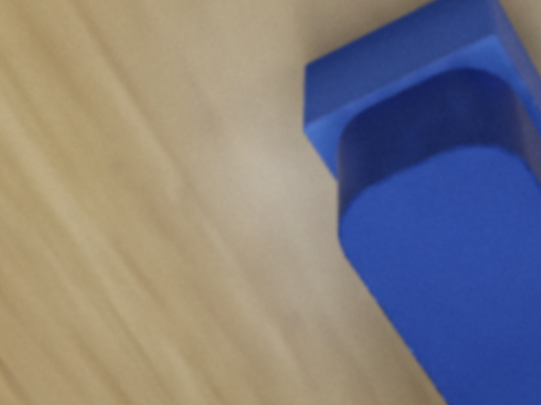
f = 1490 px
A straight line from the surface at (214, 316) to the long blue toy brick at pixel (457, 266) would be 2.7 inches long.
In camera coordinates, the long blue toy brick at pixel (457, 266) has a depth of 7.9 inches.
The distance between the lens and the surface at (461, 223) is 7.8 inches.
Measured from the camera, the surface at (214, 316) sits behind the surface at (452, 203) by 2.5 inches.
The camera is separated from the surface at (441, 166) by 7.6 inches.
